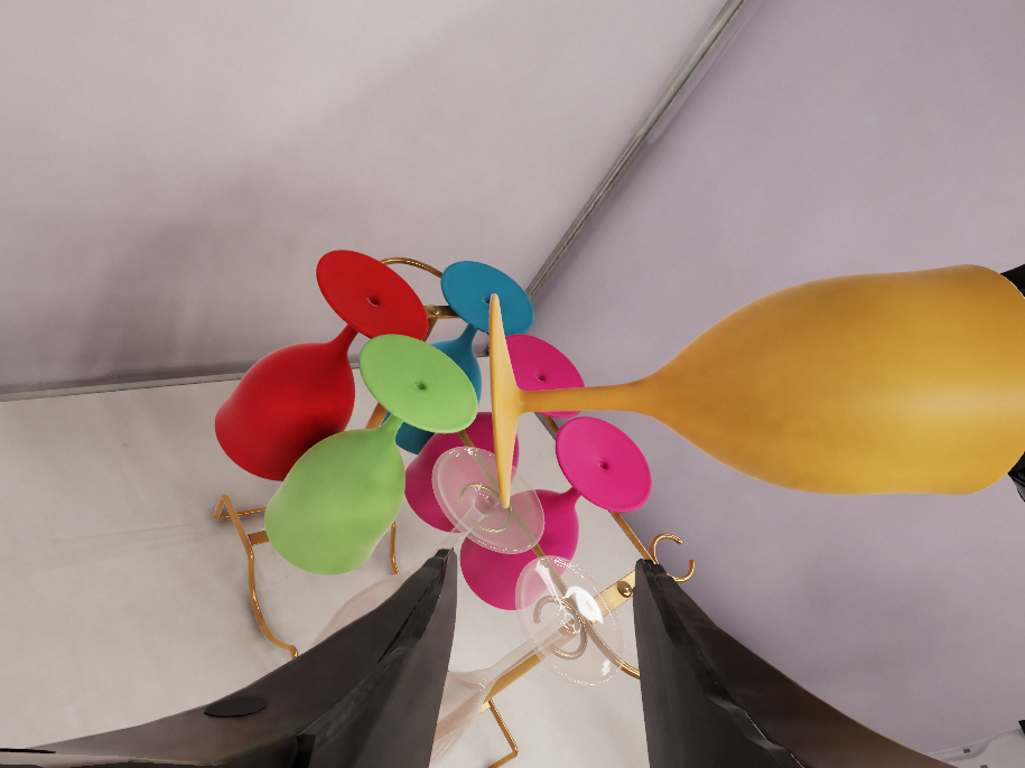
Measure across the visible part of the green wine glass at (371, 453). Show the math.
Real size ≈ 18.1 cm
Edges: (296, 566), (440, 351)
Size in the image = √((440 - 296)² + (566 - 351)²) = 259 px
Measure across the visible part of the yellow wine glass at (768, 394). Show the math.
Real size ≈ 6.5 cm
Edges: (763, 296), (774, 485)
Size in the image = √((774 - 763)² + (485 - 296)²) = 189 px
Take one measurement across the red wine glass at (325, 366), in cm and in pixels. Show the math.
Real size ≈ 18.2 cm
Edges: (253, 474), (391, 269)
Size in the image = √((391 - 253)² + (474 - 269)²) = 247 px
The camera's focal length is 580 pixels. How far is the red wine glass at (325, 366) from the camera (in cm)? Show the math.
Depth = focal length × real size / size in the image = 580 × 18.2 / 247 = 42.7 cm
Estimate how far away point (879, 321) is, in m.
0.18
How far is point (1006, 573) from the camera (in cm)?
69.7
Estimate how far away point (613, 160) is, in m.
0.86
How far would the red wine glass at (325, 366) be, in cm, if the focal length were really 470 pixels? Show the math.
Depth = focal length × real size / size in the image = 470 × 18.2 / 247 = 34.6 cm
